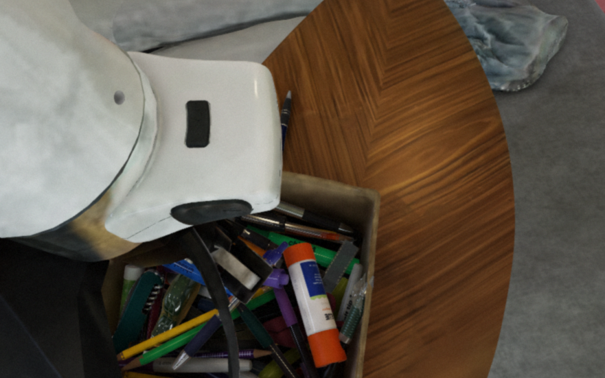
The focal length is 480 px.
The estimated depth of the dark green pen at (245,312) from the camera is 41.6 cm.
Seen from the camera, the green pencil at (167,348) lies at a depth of 40.2 cm.
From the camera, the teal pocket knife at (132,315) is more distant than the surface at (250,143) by 24.2 cm.
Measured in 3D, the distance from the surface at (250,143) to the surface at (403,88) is 45.5 cm.
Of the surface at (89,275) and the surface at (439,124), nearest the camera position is the surface at (89,275).
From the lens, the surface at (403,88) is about 60.7 cm away.
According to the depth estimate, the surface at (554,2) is 129.9 cm from the camera.
